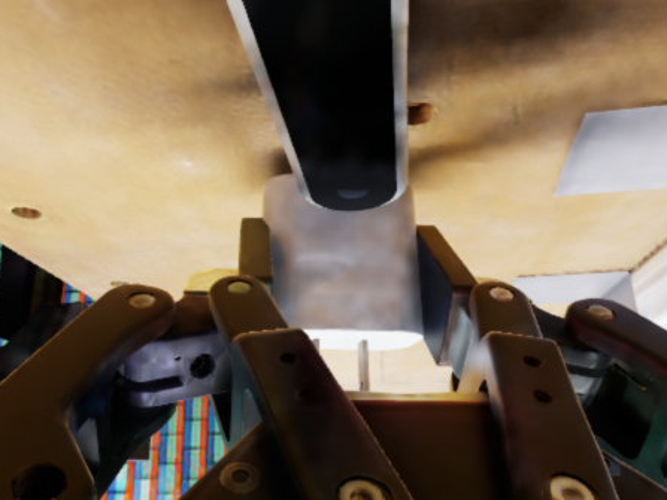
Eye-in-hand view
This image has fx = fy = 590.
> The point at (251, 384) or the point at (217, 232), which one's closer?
the point at (251, 384)
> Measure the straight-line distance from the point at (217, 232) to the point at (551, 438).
152 millimeters
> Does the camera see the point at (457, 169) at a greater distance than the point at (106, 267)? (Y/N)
N
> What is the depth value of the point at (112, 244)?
219 millimeters
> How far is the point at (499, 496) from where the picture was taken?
79 millimeters
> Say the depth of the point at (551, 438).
81 millimeters
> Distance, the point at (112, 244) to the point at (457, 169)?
129 millimeters
